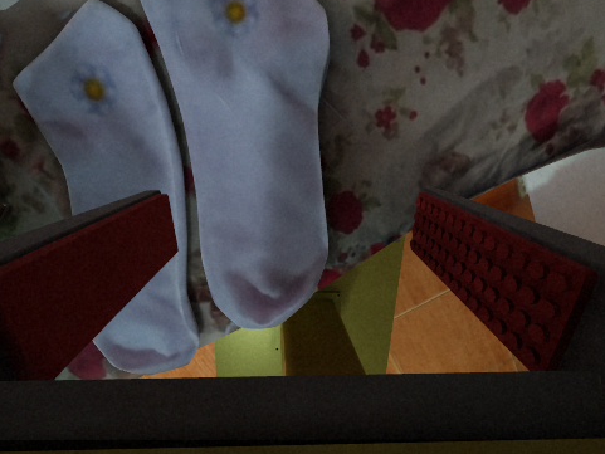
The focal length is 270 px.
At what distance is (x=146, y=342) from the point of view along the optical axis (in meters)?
0.204

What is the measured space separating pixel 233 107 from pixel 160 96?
48mm

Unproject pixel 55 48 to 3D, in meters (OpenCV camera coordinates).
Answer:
(-0.148, -0.106, 0.161)

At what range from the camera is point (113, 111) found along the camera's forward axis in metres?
0.171

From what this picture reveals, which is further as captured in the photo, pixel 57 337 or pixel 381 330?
pixel 381 330

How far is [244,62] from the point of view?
0.168 m

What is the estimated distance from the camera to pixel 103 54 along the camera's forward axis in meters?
0.163

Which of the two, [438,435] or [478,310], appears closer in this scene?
[438,435]

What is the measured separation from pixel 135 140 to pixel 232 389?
0.654ft

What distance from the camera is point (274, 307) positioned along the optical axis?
20.7cm

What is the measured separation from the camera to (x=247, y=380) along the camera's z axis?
21mm

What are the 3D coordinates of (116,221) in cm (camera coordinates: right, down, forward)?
(-4.4, -0.1, 6.3)

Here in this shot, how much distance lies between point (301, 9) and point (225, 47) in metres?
0.051

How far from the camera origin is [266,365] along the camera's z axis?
2.453 ft

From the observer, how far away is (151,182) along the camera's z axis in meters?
0.182

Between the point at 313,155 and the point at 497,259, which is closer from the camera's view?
the point at 497,259

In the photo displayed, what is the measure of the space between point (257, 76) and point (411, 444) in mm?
192
